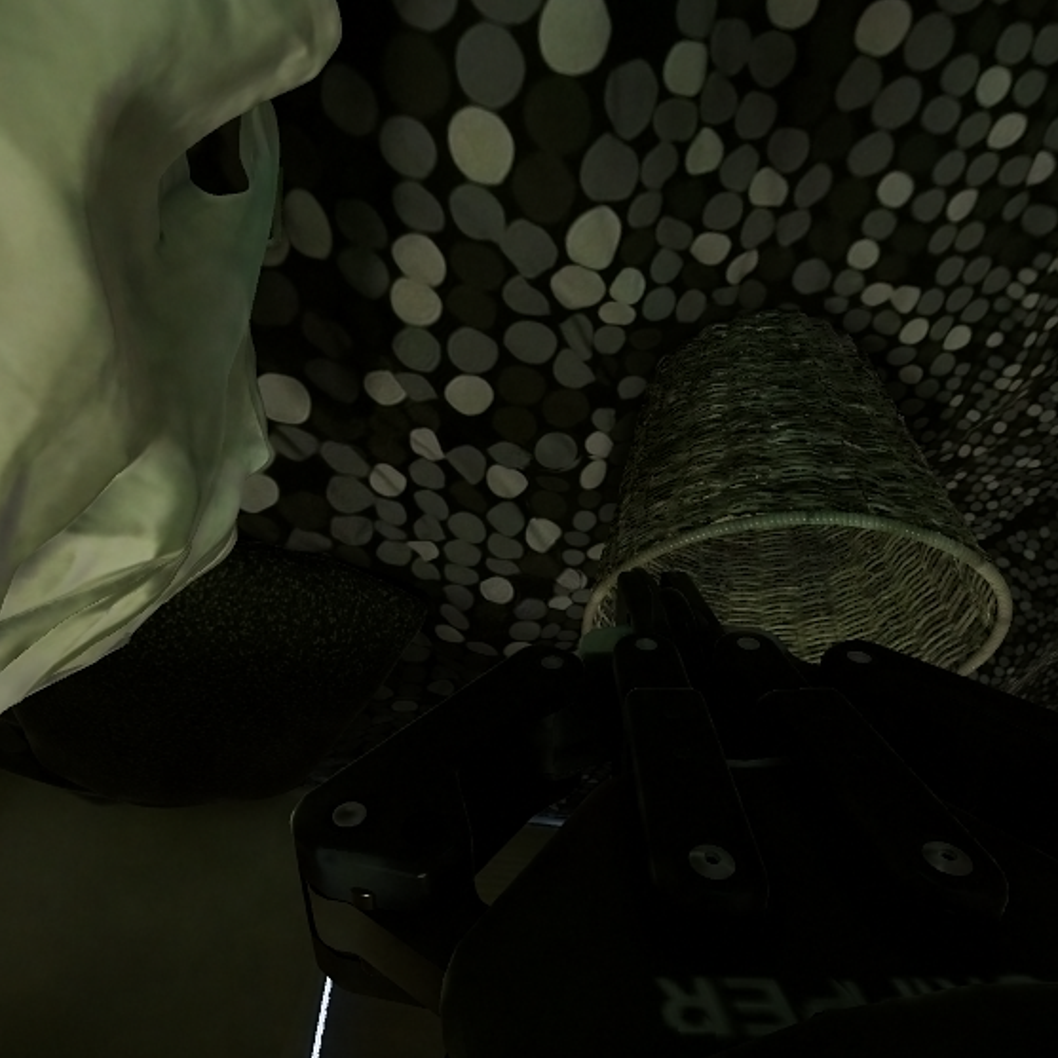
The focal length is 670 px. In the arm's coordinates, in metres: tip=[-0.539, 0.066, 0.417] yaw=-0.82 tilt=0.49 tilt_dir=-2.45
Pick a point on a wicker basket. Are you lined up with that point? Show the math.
Wicker basket: at (823, 373)
Where the gripper would land: (584, 89)
Error right in the image ≈ 0.180 m
Error up in the image ≈ -0.149 m
Image right, in the arm's axes = (cos(yaw), sin(yaw)) = (cos(-0.82), sin(-0.82)) = (0.682, -0.731)
Image up, in the arm's axes = (-sin(yaw), cos(yaw)) = (0.731, 0.682)
Move = error right · image right + error up · image up = 0.180 · (0.682, -0.731) + (-0.149) · (0.731, 0.682) = (0.014, -0.233) m
Target = tip + move = (-0.539, 0.066) + (0.014, -0.233) = (-0.525, -0.167) m
Distance to move = √(0.014² + (-0.233)²) = 0.233 m
Lined up (within 0.02 m)? 0.233 ≥ 0.02, so no
